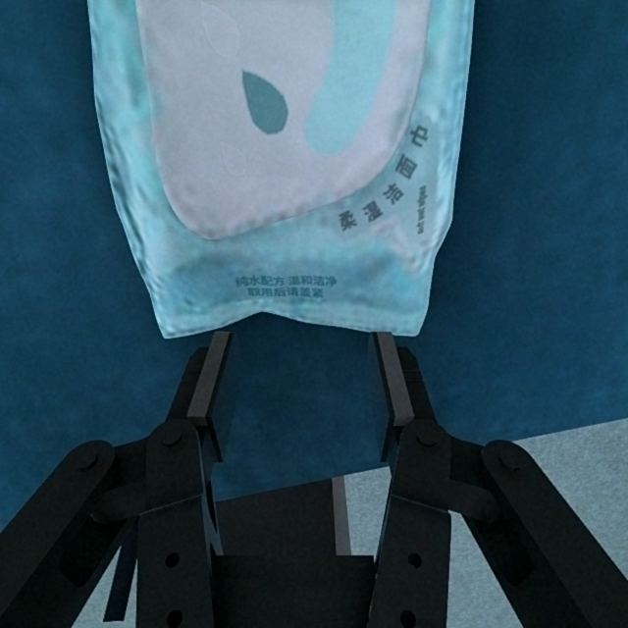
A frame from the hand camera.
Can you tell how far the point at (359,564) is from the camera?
0.075m.
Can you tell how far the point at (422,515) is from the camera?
0.075m.
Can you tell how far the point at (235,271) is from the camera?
0.133m.
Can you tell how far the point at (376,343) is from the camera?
0.123m.
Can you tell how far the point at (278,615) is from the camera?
0.068m.
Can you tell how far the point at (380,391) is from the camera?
0.114m.
